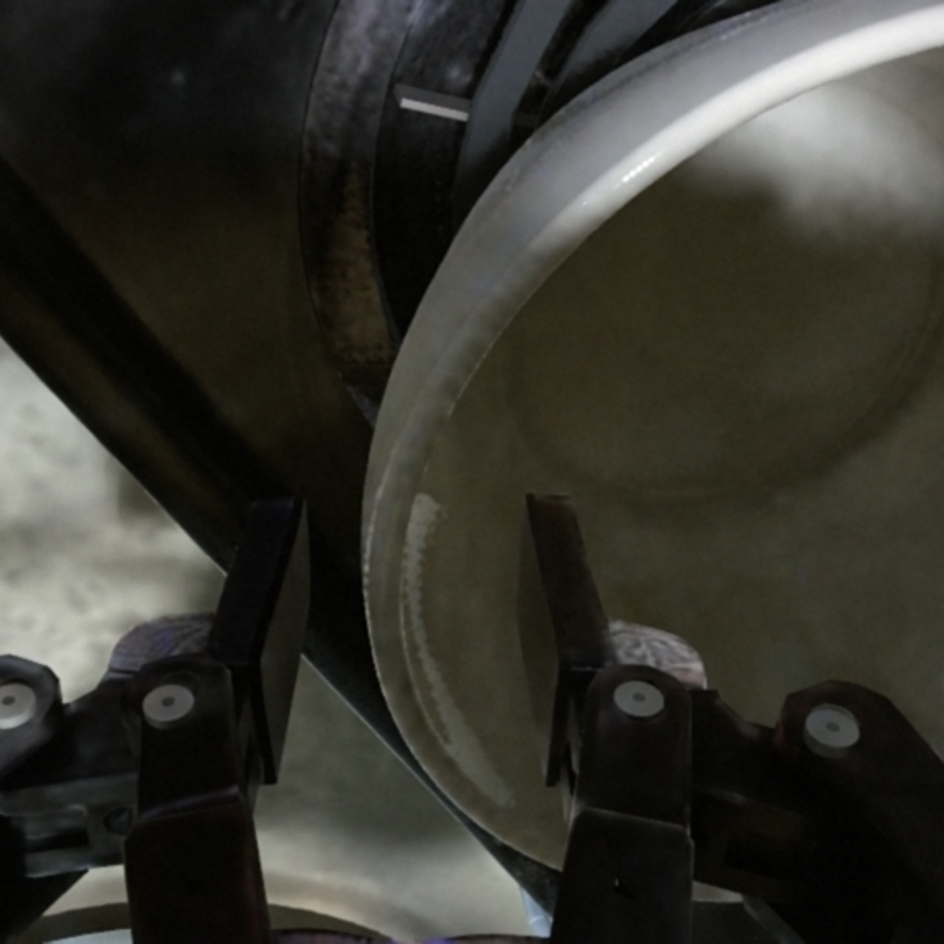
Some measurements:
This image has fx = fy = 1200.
pixel (x=253, y=263) or pixel (x=72, y=20) closer to end-of-arm tool	Pixel (x=253, y=263).
pixel (x=766, y=499) lateral position vs fingertips	Right 0.076m.
pixel (x=766, y=499) camera range	0.257m.
